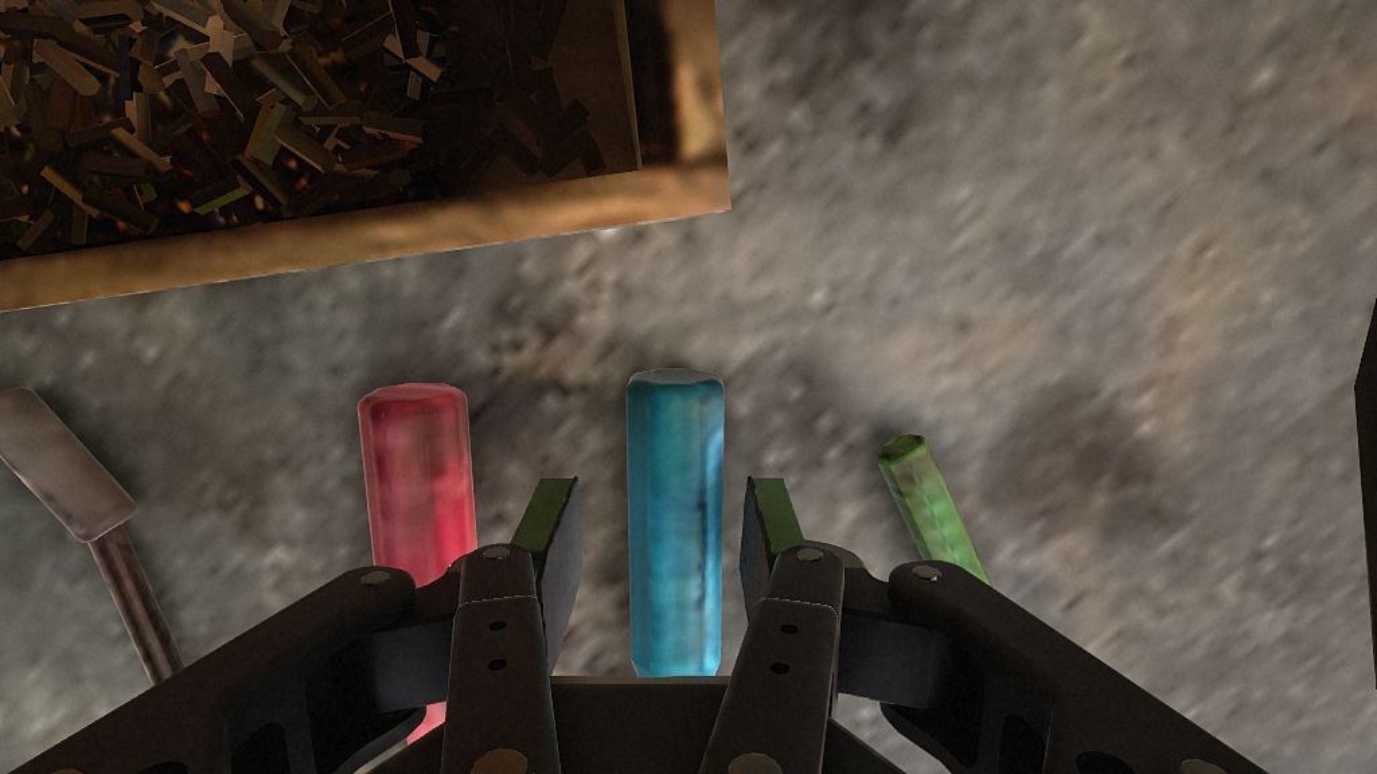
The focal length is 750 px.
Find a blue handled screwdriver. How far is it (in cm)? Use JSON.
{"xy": [677, 437], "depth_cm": 16.5}
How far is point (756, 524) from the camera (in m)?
0.150
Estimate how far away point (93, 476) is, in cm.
18.2
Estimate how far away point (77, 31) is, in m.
0.145
